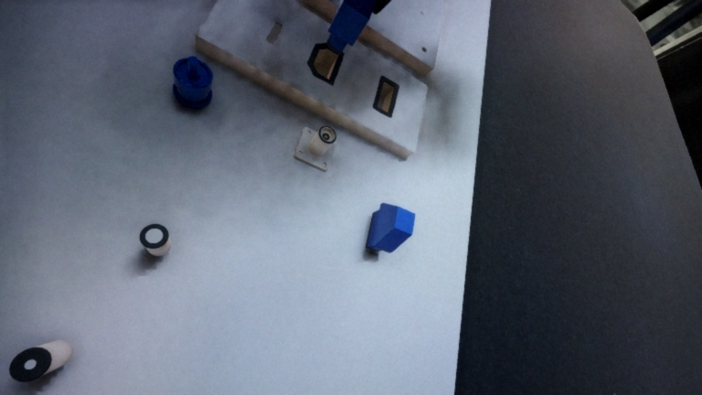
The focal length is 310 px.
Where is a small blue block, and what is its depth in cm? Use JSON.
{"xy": [385, 237], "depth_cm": 13.4}
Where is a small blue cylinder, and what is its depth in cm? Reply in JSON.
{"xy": [200, 78], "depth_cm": 12.3}
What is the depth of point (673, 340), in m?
0.258
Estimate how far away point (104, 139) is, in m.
0.115
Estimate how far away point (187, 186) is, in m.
0.123
